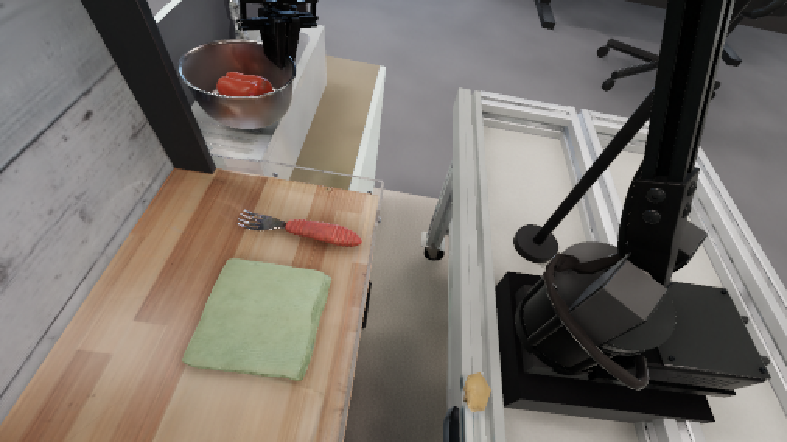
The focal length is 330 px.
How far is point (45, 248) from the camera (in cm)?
25.9
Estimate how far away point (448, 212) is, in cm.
80.2
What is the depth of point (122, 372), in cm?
27.4
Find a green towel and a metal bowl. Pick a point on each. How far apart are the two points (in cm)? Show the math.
Green towel: at (266, 327), depth ≈ 30.1 cm
Metal bowl: at (235, 52), depth ≈ 39.4 cm
Difference across the image ≈ 31.6 cm
Depth difference = 39.4 - 30.1 = 9.3 cm
Total distance = √(difference across the image² + depth difference²) = √(31.6² + 9.3²) = 32.9 cm
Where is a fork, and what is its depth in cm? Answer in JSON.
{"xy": [336, 237], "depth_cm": 35.6}
